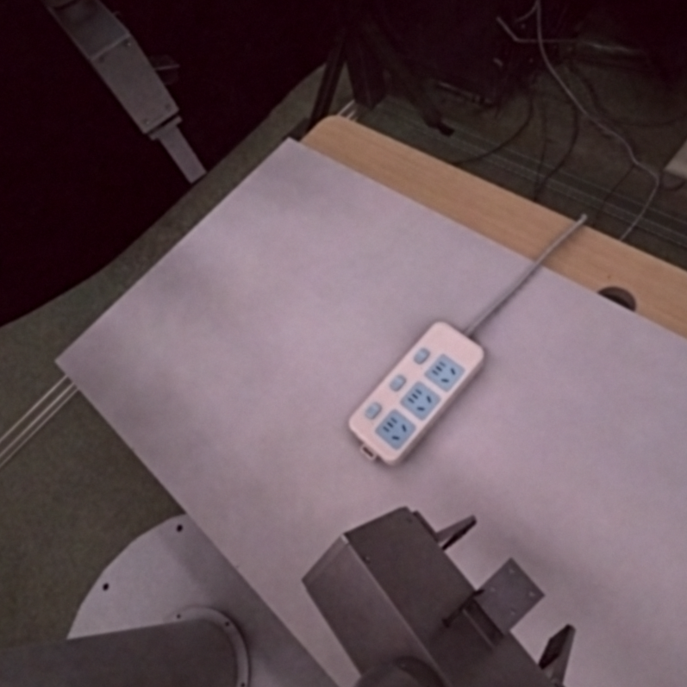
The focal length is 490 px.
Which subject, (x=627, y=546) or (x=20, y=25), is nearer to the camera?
(x=627, y=546)

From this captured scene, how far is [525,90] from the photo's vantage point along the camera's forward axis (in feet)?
5.178

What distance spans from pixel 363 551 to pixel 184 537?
2.438 feet

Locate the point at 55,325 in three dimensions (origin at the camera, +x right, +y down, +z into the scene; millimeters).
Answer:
(-917, -60, 1588)

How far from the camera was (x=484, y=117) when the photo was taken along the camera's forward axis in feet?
5.141

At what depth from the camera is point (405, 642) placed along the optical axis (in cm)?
26.1

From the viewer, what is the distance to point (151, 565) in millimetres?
913

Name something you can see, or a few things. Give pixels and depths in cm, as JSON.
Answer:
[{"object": "grey power cord", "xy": [575, 226], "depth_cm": 61.7}, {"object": "white power strip", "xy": [425, 377], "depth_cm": 54.8}]

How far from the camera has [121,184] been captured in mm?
1524

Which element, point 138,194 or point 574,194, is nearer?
point 574,194

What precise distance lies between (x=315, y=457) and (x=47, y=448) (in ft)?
3.818

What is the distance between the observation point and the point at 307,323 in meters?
0.642

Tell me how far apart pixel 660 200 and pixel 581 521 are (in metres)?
1.181

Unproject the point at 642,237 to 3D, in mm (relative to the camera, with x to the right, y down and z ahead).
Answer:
(787, -280, 1277)

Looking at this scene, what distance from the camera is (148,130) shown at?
0.501 metres

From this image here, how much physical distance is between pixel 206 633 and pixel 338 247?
621mm

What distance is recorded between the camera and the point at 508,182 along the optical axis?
144.2 centimetres

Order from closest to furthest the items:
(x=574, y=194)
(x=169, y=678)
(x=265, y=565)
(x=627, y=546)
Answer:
(x=627, y=546)
(x=265, y=565)
(x=169, y=678)
(x=574, y=194)
